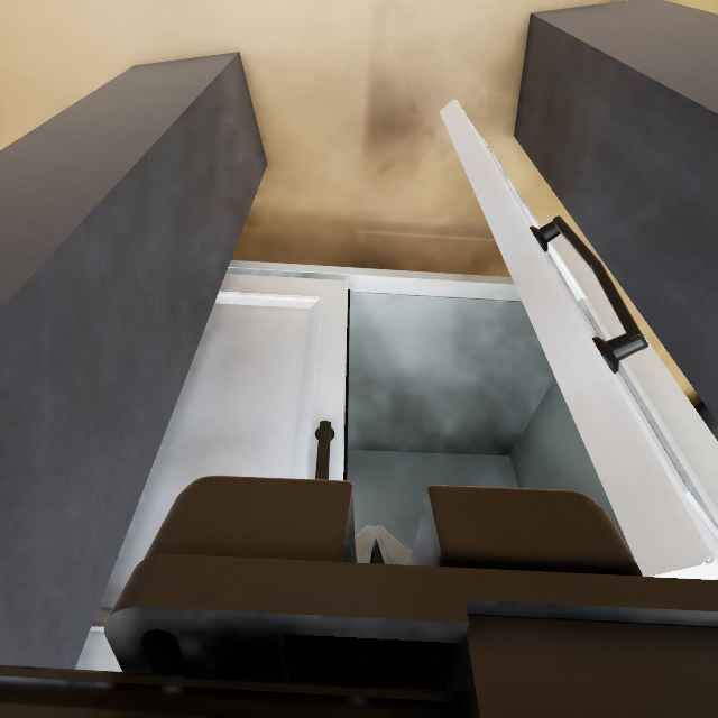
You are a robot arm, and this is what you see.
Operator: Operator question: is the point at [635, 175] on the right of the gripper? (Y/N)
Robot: Y
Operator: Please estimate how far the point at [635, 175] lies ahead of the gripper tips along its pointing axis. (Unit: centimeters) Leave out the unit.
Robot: 26.4
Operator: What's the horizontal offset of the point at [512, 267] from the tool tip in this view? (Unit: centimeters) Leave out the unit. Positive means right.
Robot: 7.0
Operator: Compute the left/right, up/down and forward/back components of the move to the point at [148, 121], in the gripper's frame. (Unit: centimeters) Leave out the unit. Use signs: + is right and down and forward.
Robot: -19.6, -12.7, 30.3
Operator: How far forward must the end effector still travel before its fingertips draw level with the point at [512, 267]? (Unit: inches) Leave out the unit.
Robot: 4.8
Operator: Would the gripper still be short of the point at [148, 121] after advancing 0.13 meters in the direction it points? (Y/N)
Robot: Y
